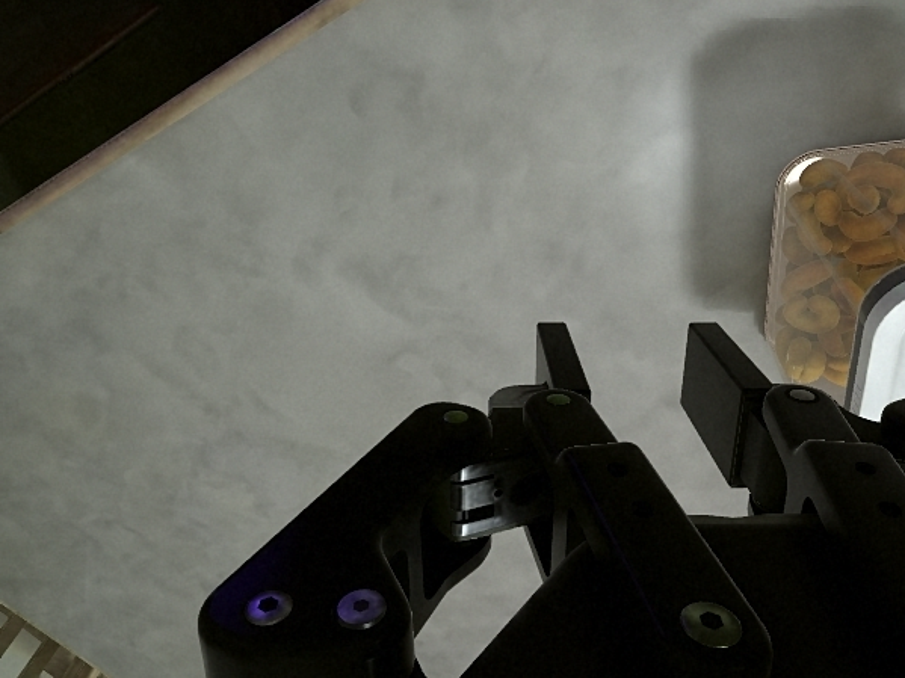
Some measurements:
In the wrist camera's image, what's the vertical gap between the spot at (639, 432) and the gripper's pointing direction? Give it in inches. Round it. Answer in JSON. Use signs: + is up.
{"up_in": -8}
Fingertips: closer than 10 inches to the spot at (118, 323)? Answer in JSON.
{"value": false}
If the gripper were to line up with the spot at (639, 432), would it shift left or right? Answer in JSON.
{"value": "right"}
Determine the axial distance between the fingertips and the spot at (639, 432). Give it in inches. Round it. Answer in JSON.
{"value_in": 12}
